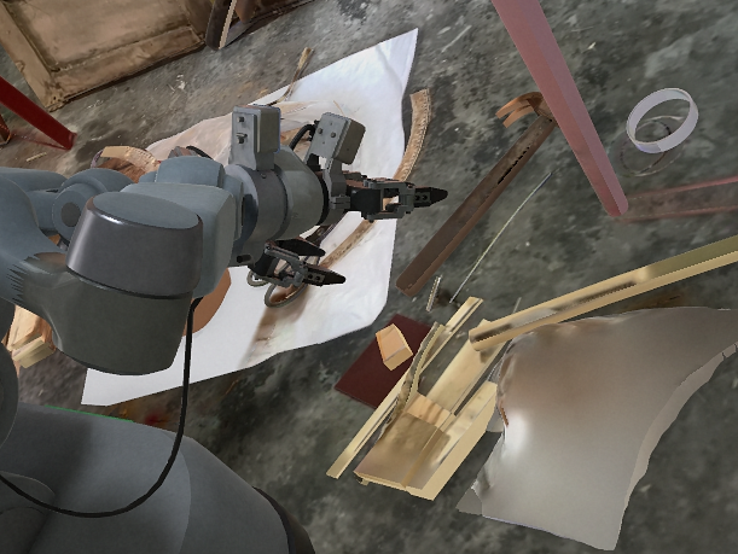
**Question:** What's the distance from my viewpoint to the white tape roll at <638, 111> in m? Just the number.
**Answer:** 1.93

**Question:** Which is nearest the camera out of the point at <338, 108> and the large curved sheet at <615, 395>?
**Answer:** large curved sheet at <615, 395>

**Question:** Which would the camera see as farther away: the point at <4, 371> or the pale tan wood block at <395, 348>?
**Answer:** pale tan wood block at <395, 348>

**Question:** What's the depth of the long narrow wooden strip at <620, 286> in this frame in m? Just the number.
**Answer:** 1.75

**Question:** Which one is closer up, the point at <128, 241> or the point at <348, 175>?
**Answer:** point at <128, 241>

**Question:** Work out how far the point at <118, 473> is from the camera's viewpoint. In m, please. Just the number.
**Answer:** 1.65

